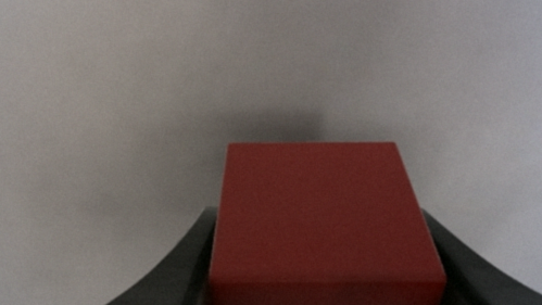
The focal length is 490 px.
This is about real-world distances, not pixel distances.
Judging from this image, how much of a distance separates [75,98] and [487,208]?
0.476 feet

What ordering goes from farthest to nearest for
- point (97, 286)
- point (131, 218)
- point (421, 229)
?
point (97, 286) → point (131, 218) → point (421, 229)

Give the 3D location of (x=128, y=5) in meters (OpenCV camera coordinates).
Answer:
(-0.039, -0.040, 0.134)

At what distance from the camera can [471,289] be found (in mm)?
91

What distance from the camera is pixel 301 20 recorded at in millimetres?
136

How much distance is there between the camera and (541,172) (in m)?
0.167

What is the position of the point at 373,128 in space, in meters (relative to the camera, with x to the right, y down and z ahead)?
(0.033, -0.008, 0.157)

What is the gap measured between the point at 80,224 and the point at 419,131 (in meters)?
0.125

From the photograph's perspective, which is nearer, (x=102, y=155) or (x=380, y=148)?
(x=380, y=148)

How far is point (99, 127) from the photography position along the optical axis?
0.157 meters

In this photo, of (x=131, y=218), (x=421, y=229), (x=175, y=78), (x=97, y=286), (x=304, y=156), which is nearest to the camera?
(x=421, y=229)

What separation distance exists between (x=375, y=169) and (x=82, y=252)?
0.125m

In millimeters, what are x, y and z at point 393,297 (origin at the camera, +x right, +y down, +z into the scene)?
(24, 29, 96)

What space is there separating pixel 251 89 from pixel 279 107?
0.42 inches

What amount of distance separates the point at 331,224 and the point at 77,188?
0.104 metres

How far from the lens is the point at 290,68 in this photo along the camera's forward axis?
0.145m

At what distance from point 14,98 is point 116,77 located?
3.4 centimetres

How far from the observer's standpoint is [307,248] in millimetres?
100

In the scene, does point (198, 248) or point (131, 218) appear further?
point (131, 218)

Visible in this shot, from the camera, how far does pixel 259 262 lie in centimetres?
9.7

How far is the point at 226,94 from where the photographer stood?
150mm

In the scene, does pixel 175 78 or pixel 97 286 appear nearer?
pixel 175 78

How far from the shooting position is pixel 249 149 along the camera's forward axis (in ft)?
0.425
